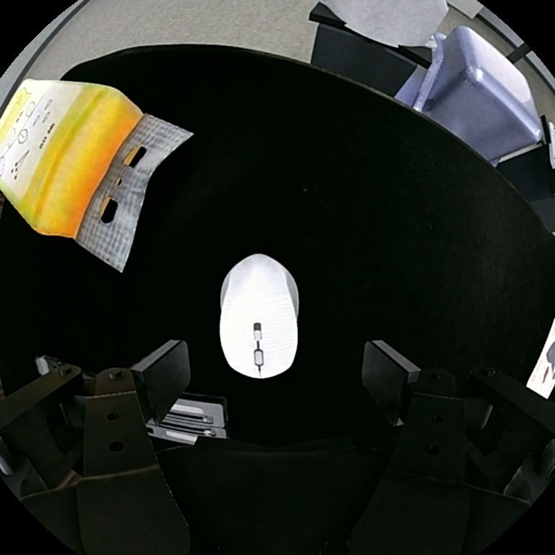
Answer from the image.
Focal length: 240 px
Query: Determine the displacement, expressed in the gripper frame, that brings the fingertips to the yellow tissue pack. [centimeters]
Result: left: 14.5 cm / up: 13.3 cm / forward: 1.7 cm
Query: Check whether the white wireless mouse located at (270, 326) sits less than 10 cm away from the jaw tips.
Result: yes
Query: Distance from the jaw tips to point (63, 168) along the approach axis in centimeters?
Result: about 1.2 cm
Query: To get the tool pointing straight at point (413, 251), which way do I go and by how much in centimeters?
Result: right: 12.8 cm / up: 5.7 cm
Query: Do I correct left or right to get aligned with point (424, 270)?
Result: right
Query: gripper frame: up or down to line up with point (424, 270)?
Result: up
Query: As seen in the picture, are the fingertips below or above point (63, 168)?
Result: below
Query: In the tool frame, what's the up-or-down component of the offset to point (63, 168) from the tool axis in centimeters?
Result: up: 11.8 cm
